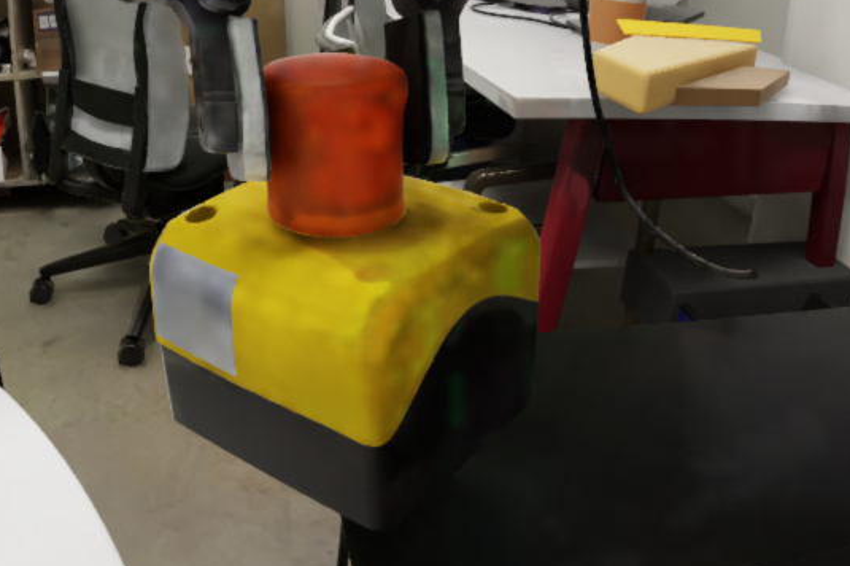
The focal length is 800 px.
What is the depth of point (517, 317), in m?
0.210
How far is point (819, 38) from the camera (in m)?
1.364
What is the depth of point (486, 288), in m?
0.196
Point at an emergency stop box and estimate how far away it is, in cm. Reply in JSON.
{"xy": [390, 342], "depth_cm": 16.3}
